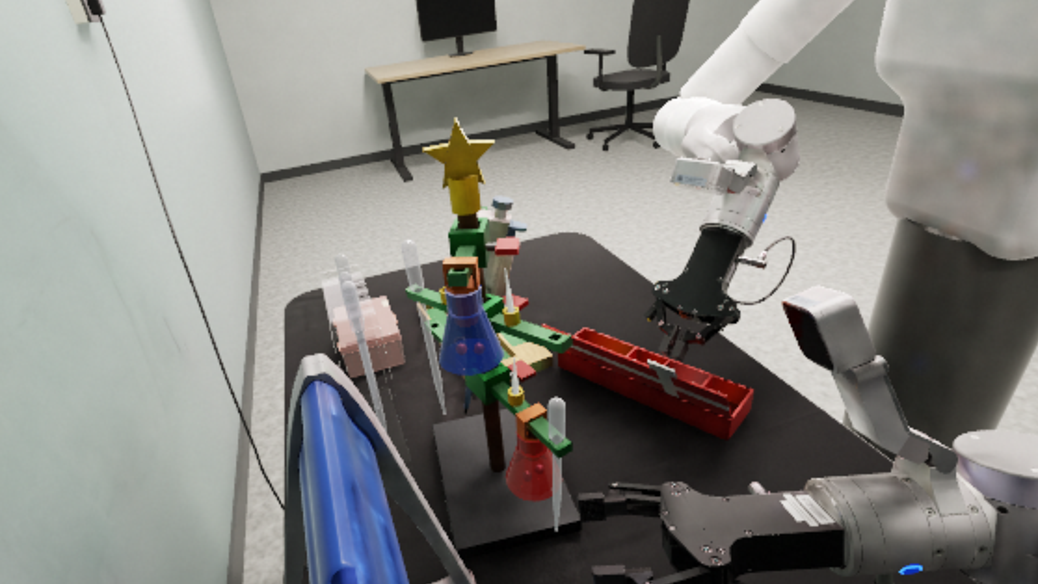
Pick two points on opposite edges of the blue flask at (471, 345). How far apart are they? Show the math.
True size ≈ 6.3 cm
Opposite edges: (471, 292), (471, 375)
Size in the image = 375 − 292 = 83 px
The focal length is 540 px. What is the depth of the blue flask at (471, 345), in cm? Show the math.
Distance = focal length × true size ÷ size in the image = 540 × 6.3 ÷ 83 = 41.0 cm
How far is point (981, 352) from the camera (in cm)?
65.1
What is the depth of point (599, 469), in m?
0.57
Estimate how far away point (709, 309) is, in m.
0.56
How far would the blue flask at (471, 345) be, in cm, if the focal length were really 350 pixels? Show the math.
Distance = focal length × true size ÷ size in the image = 350 × 6.3 ÷ 83 = 26.6 cm
